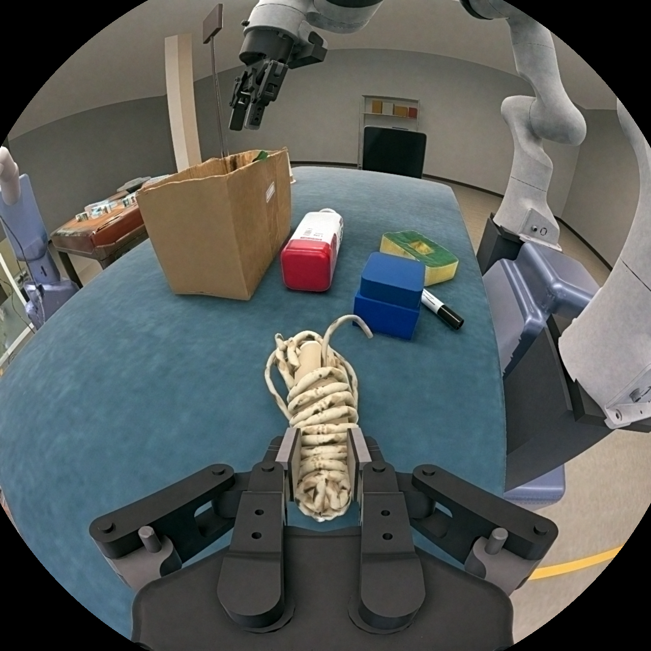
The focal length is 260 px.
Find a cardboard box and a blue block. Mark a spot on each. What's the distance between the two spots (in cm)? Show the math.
Cardboard box: at (241, 220), depth ≈ 25.0 cm
Blue block: at (386, 292), depth ≈ 23.1 cm
Difference in the image plane ≈ 16.9 cm
Depth difference = 25.0 - 23.1 = 1.9 cm
Straight-line distance = sqrt(difference in the image plane^2 + depth difference^2) = sqrt(16.9^2 + 1.9^2) = 17.0 cm
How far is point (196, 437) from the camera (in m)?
0.178
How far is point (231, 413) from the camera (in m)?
0.197
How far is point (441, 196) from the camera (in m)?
0.733
